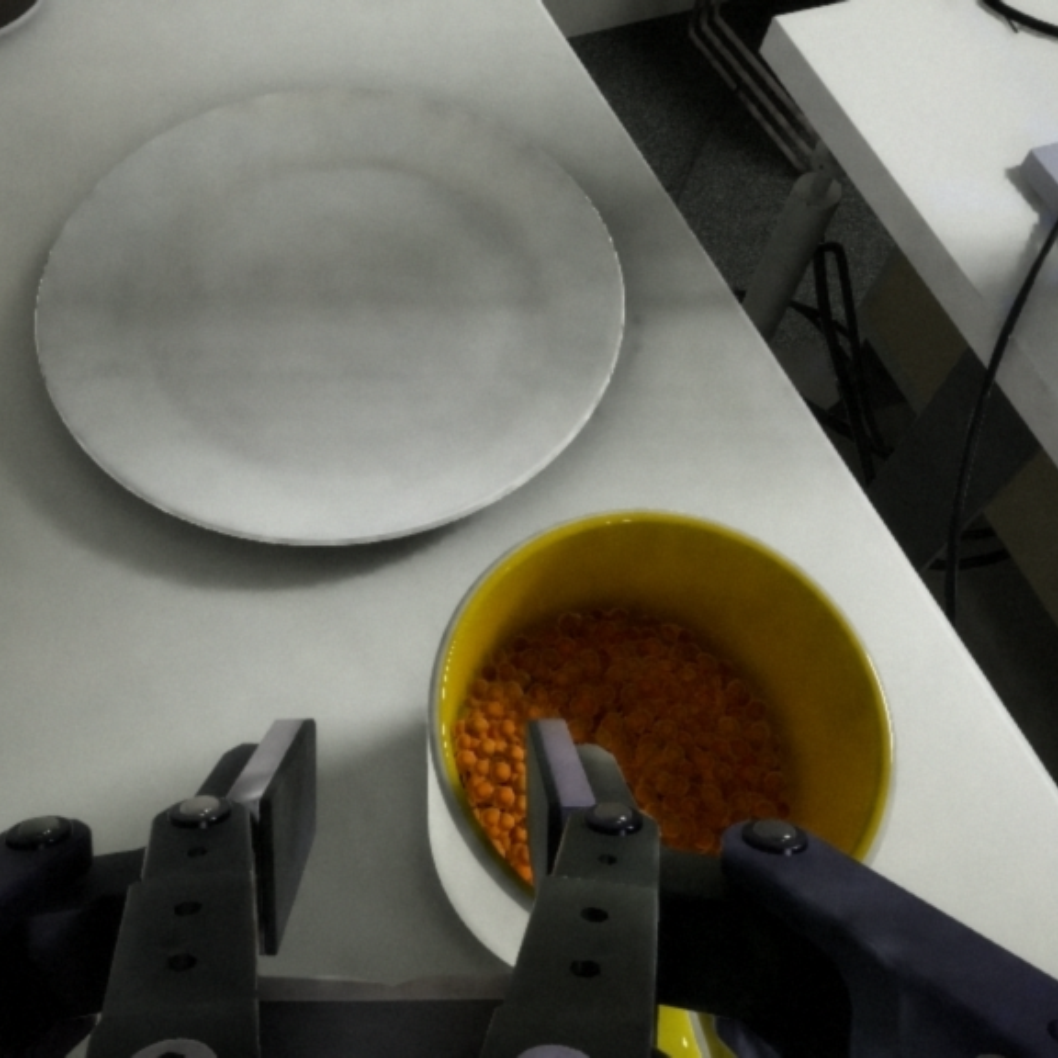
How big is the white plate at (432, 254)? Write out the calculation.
True size ≈ 18.7 cm
Edge pixels: (35, 315), (624, 315)
Apparent size = 624 - 35 = 589 px
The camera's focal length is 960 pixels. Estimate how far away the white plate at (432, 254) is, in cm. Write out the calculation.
Depth = focal length * true size / apparent size = 960 * 18.7 / 589 = 30.5 cm
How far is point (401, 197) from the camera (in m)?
0.349
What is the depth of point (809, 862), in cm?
10.8
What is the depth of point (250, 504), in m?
0.278
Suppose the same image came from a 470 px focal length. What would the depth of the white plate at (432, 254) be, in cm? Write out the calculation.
Depth = focal length * true size / apparent size = 470 * 18.7 / 589 = 14.9 cm
